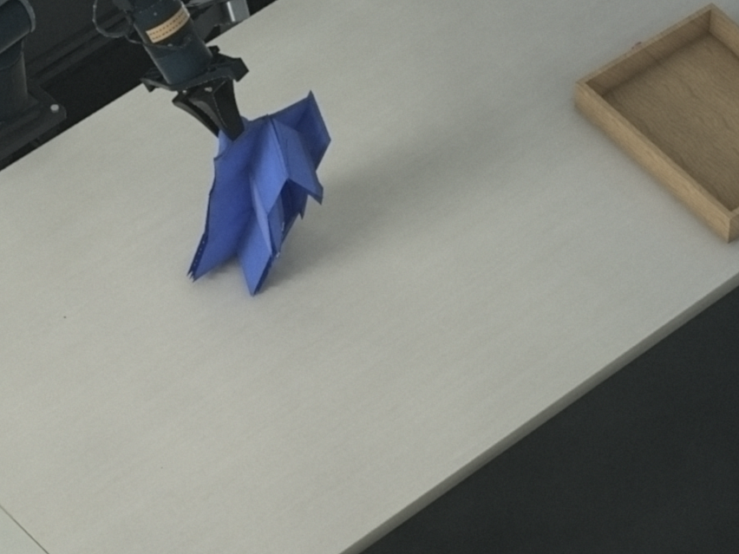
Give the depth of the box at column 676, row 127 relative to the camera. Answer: 4.35 m
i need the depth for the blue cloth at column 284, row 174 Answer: 4.03 m
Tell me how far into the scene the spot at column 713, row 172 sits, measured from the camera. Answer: 4.30 m
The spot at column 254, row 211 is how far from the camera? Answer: 4.18 m
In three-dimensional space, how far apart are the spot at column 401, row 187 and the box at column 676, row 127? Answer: 0.34 m
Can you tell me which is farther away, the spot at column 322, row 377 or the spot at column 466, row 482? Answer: The spot at column 466, row 482
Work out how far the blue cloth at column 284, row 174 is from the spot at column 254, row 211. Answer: 0.16 m
